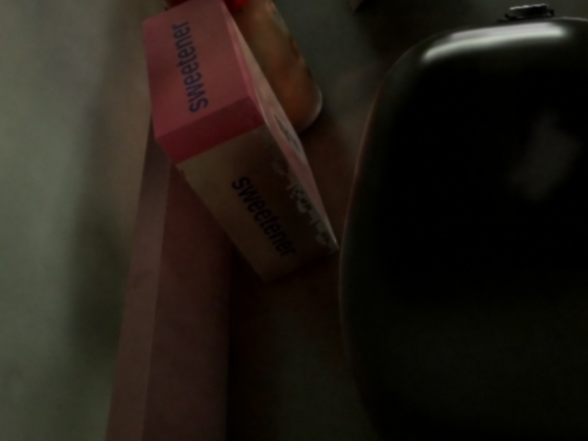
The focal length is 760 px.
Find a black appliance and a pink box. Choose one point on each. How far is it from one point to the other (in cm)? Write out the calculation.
Black appliance: pixel (483, 397), depth ≈ 29.7 cm
Pink box: pixel (237, 177), depth ≈ 46.6 cm
Difference in the image plane ≈ 14.8 cm
Depth difference = 46.6 - 29.7 = 16.9 cm
Total distance = sqrt(difference in the image plane^2 + depth difference^2) = sqrt(14.8^2 + 16.9^2) = 22.5 cm
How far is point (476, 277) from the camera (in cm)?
29.9
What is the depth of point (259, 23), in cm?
55.8
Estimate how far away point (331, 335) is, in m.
0.503
